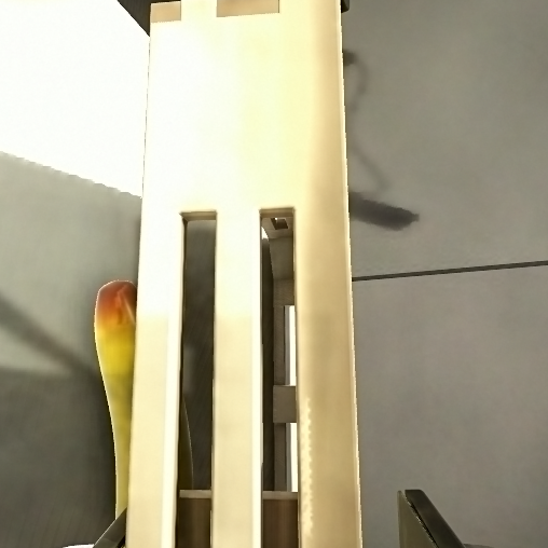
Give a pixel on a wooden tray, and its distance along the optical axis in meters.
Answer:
(283, 155), 0.104 meters

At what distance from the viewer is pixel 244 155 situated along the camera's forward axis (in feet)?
0.35

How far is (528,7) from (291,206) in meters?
1.28

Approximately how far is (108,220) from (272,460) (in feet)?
0.81

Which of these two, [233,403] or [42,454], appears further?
[42,454]

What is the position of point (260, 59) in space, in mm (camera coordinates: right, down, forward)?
(-4, -57, 109)

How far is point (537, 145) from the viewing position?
926 millimetres

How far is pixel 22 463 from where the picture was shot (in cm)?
17.4

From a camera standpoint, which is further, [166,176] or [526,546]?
[526,546]

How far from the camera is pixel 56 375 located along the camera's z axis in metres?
0.19

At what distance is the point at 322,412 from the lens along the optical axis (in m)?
0.09

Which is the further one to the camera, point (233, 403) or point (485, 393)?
point (485, 393)

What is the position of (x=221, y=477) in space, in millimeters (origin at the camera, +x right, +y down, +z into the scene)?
(-12, 46, 94)

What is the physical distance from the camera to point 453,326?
3.068 feet

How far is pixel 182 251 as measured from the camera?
0.11 meters

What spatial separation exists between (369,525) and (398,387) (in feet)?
1.04

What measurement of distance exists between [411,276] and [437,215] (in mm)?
166

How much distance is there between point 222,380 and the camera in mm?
97
